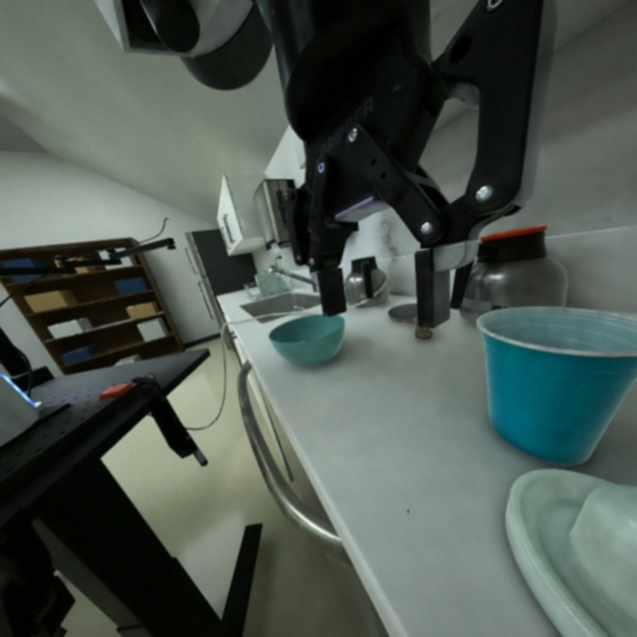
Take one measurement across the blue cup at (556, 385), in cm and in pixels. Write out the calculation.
Actual span ≈ 13.6 cm
Edges: (556, 306), (556, 463)
Span in pixels = 463 - 306 = 157 px
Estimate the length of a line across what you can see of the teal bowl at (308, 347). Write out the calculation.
Actual span ≈ 14.5 cm
Edges: (273, 348), (344, 333)
Span in pixels = √((344 - 273)² + (348 - 333)²) = 73 px
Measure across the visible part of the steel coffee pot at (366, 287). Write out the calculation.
Actual span ≈ 17.4 cm
Edges: (361, 258), (370, 306)
Span in pixels = √((370 - 361)² + (306 - 258)²) = 49 px
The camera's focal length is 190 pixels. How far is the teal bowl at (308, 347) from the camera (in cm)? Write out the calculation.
Distance = focal length · actual span / span in pixels = 190 · 14.5 / 73 = 37.7 cm
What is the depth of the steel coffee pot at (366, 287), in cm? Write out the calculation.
Distance = focal length · actual span / span in pixels = 190 · 17.4 / 49 = 67.5 cm
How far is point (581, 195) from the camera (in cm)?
36.6
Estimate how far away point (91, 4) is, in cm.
80.4
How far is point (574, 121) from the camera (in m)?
0.35
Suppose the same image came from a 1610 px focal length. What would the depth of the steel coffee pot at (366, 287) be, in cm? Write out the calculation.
Distance = focal length · actual span / span in pixels = 1610 · 17.4 / 49 = 571.7 cm
